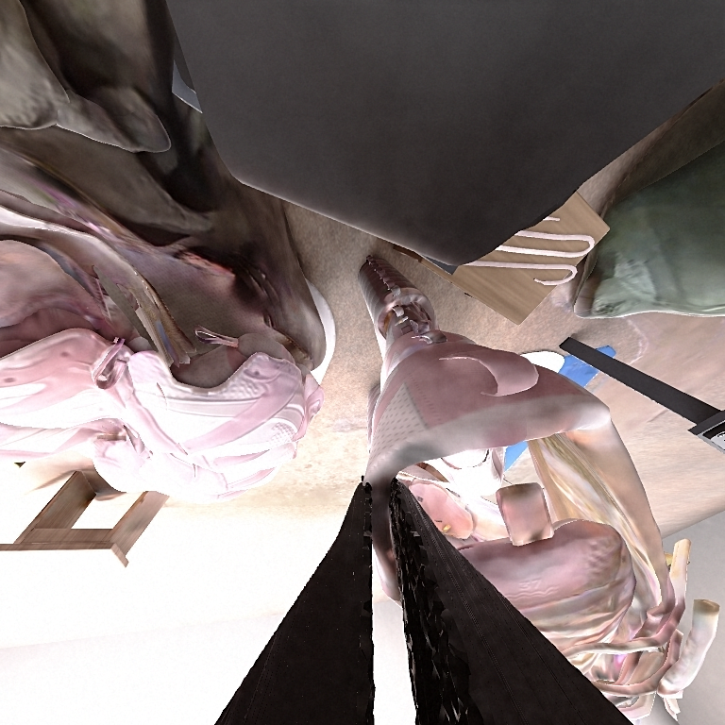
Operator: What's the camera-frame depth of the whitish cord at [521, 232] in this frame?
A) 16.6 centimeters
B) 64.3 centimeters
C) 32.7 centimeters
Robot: C
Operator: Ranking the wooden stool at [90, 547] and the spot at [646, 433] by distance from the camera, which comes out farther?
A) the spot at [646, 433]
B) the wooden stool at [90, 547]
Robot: A
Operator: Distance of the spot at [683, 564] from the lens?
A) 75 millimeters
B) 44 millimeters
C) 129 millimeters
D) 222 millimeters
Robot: A
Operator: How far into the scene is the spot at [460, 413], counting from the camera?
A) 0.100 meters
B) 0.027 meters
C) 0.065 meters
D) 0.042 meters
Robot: C
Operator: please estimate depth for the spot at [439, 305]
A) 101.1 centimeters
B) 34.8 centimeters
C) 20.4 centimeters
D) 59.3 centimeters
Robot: D
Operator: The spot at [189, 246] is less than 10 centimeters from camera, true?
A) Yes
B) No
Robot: B
